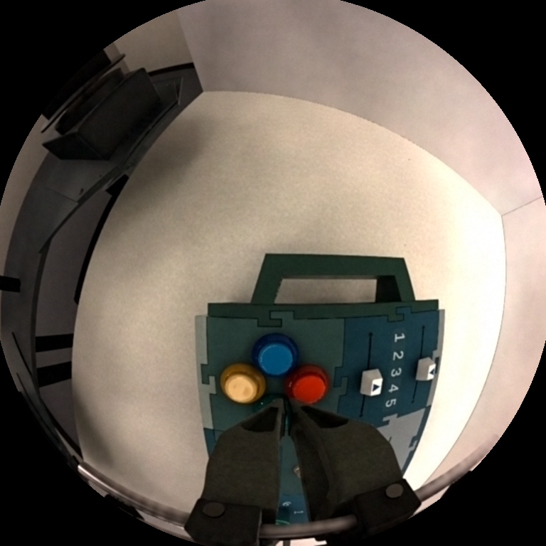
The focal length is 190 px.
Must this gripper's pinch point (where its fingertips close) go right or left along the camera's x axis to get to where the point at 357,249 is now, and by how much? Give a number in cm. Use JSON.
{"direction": "right", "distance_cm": 9.5}

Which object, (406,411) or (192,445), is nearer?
(406,411)

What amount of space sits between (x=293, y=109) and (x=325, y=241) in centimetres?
26.1

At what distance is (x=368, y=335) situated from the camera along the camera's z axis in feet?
0.421

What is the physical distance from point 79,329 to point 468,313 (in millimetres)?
672

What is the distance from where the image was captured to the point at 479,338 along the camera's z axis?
0.637ft

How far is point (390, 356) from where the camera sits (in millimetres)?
125

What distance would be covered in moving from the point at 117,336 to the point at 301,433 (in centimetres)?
27.6

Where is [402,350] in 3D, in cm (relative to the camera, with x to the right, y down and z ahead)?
(10.7, 6.3, 12.5)

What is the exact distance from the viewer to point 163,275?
0.220 metres

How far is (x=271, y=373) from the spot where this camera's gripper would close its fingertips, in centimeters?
2.6

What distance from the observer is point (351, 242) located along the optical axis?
0.727ft

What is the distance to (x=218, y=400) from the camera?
12.3 cm

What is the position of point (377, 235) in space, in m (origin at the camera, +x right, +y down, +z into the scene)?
(0.135, -0.048, 0.222)

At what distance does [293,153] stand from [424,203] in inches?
8.72

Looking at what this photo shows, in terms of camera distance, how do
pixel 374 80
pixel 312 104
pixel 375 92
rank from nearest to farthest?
pixel 374 80, pixel 375 92, pixel 312 104

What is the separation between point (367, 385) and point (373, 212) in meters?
0.210

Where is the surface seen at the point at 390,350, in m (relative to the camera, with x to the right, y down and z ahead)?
(0.094, 0.061, 0.126)

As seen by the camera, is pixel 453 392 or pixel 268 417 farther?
pixel 453 392

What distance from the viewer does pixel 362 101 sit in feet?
0.720

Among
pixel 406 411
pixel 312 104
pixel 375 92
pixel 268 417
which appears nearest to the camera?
pixel 268 417

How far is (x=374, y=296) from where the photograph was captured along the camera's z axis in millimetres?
212

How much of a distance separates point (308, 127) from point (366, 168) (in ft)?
0.380

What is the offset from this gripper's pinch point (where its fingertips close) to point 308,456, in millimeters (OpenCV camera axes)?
(9, 3, -39)

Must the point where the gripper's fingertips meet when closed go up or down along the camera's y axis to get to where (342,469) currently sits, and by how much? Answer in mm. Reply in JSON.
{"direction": "up", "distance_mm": 32}

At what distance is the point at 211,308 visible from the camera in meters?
0.134
